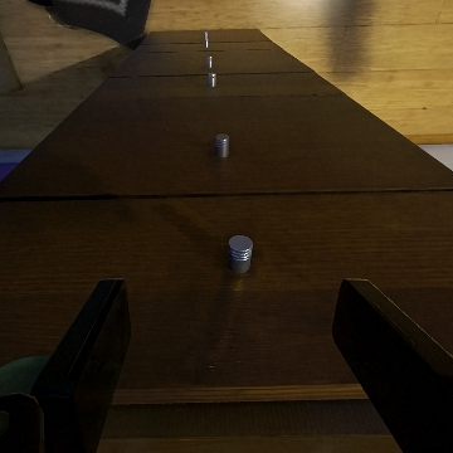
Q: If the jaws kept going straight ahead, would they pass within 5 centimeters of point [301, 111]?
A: No.
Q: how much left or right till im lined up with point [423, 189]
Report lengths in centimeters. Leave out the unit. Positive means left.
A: -14.9
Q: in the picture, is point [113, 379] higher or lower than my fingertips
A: Lower.
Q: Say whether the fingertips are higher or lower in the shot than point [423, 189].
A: Lower.
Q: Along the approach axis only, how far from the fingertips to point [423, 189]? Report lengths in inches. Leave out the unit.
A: 4.6
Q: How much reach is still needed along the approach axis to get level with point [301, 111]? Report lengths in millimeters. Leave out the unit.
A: 273
